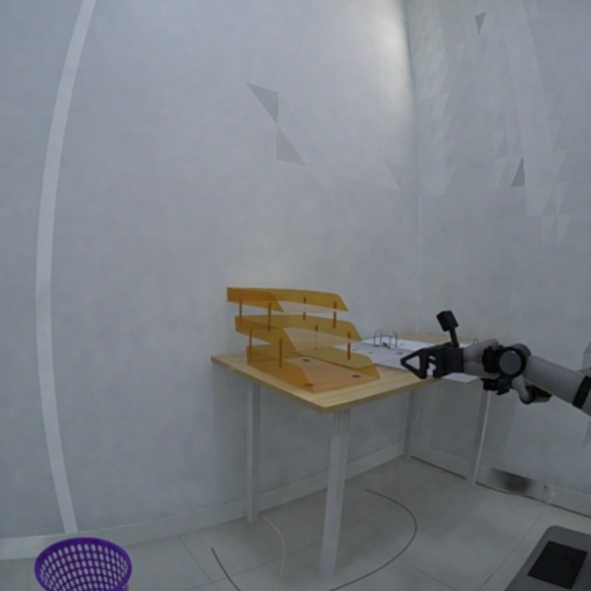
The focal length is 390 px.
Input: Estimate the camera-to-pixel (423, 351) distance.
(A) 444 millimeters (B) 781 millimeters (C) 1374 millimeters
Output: B
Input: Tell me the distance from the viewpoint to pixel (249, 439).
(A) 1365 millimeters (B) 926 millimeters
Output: A
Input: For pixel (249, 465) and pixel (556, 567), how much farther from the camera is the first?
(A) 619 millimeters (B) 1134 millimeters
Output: A
